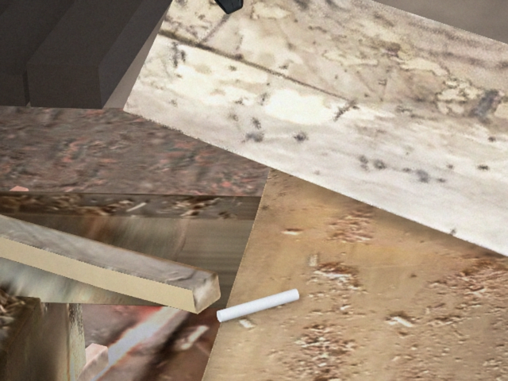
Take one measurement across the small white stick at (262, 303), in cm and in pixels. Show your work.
Physical size ≈ 6.1 cm
Edges: (217, 317), (298, 293)
Size in the image = √((298 − 217)² + (317 − 293)²) = 84 px
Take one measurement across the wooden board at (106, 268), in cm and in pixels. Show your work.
Physical size ≈ 3.5 cm
Edges: (101, 288), (113, 245)
Size in the image = √((113 − 101)² + (288 − 245)²) = 45 px
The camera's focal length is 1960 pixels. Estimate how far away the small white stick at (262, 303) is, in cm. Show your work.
Depth = focal length × physical size / size in the image = 1960 × 6.1 / 84 = 142.3 cm
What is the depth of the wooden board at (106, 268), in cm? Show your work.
Depth = focal length × physical size / size in the image = 1960 × 3.5 / 45 = 152.4 cm
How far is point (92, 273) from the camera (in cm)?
145.9
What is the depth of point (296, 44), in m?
1.416
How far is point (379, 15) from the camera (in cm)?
138.3
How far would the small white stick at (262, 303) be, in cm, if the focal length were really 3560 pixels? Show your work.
Depth = focal length × physical size / size in the image = 3560 × 6.1 / 84 = 258.5 cm
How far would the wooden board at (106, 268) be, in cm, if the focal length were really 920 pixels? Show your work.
Depth = focal length × physical size / size in the image = 920 × 3.5 / 45 = 71.6 cm
